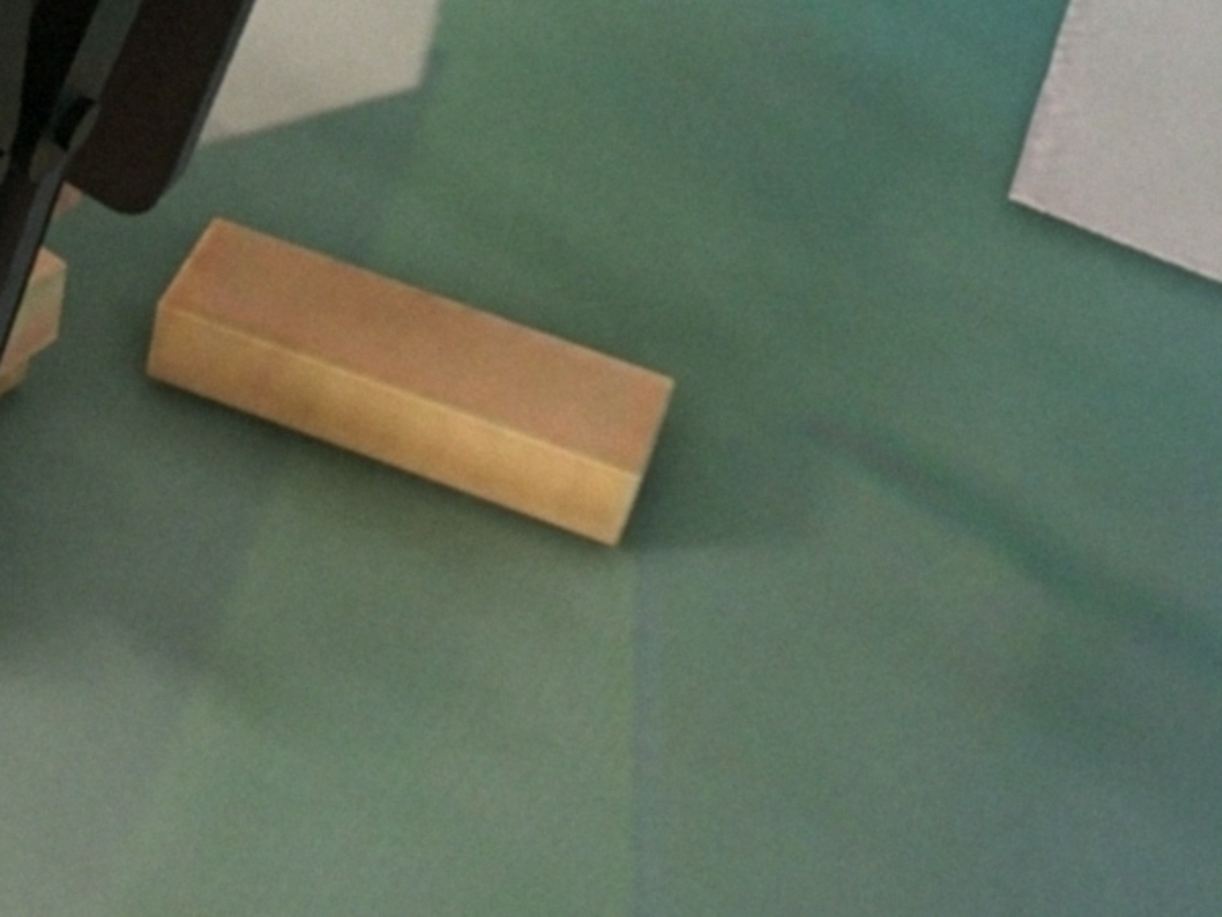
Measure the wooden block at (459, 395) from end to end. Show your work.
True size ≈ 7.5 cm
Endpoints: (167, 289), (647, 464)
Size in pixels = √((647 - 167)² + (464 - 289)²) = 511 px
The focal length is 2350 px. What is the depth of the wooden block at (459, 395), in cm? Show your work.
Depth = focal length · true size / size in pixels = 2350 · 7.5 / 511 = 34.5 cm
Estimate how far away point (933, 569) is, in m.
0.35
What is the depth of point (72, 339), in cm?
36.1
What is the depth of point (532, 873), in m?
0.30
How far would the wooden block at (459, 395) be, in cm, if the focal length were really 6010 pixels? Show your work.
Depth = focal length · true size / size in pixels = 6010 · 7.5 / 511 = 88.2 cm
